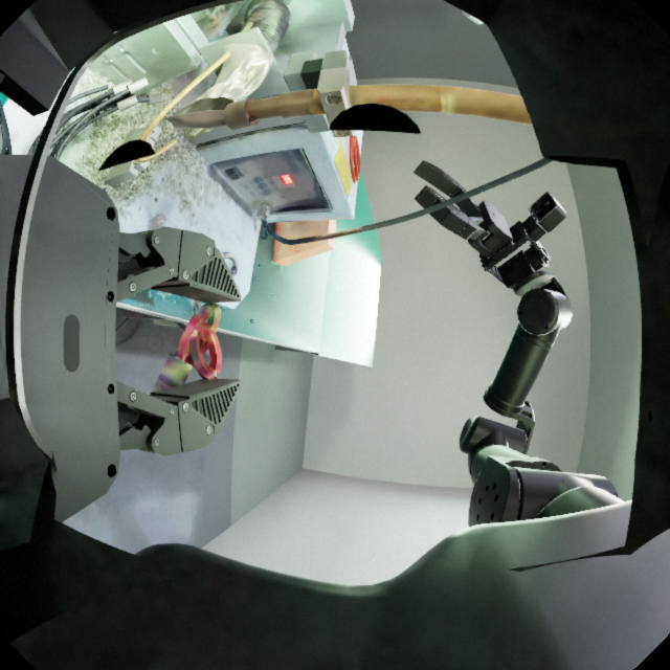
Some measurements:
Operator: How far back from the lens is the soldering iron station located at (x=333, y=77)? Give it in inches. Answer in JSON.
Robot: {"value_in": 4.9}
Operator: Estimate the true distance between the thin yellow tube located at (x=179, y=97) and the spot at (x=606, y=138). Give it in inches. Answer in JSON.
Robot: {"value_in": 8.8}
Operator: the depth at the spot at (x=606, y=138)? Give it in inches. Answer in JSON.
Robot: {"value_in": 0.4}
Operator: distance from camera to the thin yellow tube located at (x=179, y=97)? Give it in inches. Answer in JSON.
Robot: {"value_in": 5.5}
